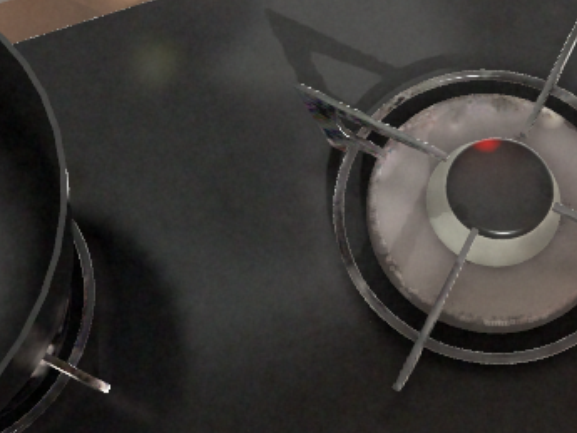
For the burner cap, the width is 1.9 inches.
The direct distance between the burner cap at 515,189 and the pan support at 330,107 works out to 3.5 inches.
